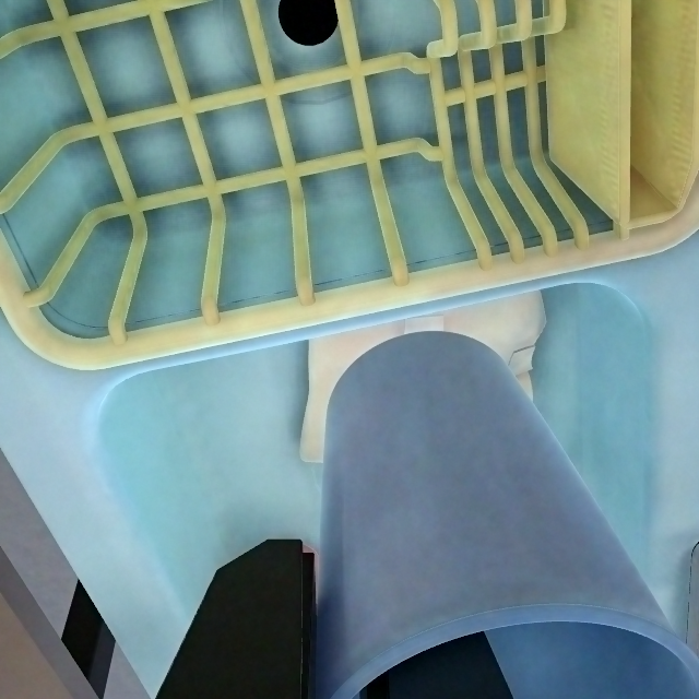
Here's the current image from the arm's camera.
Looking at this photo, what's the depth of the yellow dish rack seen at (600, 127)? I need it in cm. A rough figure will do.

Roughly 19 cm.

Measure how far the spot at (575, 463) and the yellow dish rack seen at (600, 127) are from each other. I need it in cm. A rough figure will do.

Straight line: 17 cm.

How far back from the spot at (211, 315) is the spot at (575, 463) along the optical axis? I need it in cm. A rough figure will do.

The spot at (575, 463) is 12 cm farther back.

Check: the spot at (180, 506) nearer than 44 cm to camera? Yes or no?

Yes.

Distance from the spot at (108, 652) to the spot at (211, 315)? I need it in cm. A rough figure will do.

roughly 58 cm

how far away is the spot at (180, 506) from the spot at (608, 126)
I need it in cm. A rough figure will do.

~20 cm

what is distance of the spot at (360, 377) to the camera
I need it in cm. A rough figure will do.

14 cm from the camera.

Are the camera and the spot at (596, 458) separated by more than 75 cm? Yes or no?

No.

